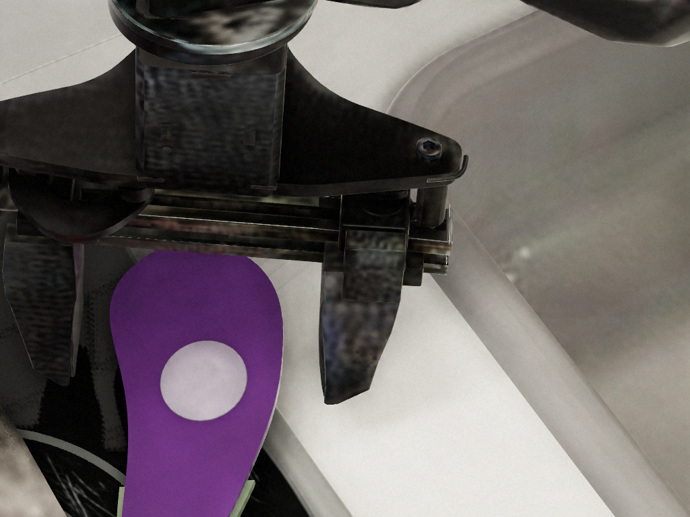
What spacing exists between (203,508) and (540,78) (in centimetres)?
15.7

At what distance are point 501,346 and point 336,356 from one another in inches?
2.00

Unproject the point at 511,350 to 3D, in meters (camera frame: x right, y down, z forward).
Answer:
(0.037, 0.020, 0.559)

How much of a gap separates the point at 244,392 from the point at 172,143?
71mm

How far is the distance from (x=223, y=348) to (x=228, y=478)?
0.098 ft

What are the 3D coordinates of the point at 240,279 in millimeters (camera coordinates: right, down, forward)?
(-22, 5, 545)

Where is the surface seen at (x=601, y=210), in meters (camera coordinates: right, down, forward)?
(0.067, -0.013, 0.657)

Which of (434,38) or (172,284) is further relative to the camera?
(434,38)

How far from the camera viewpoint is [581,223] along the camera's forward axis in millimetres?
655

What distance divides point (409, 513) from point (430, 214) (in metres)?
0.071

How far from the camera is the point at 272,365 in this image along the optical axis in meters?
0.535

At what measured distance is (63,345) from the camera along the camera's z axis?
526mm

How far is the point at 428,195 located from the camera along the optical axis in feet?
1.657

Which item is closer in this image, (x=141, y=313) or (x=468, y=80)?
(x=141, y=313)

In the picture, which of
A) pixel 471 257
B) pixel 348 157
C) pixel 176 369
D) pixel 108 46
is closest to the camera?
pixel 348 157

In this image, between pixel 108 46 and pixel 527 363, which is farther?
pixel 108 46

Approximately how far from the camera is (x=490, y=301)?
0.565 metres

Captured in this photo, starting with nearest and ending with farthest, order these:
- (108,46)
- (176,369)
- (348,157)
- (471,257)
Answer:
(348,157) < (176,369) < (471,257) < (108,46)

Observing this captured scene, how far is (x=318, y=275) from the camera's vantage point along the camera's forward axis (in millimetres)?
576

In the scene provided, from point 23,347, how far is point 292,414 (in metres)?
0.061

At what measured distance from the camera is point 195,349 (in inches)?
21.18

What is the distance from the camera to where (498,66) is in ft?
1.996

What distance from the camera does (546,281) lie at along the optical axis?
64.4cm
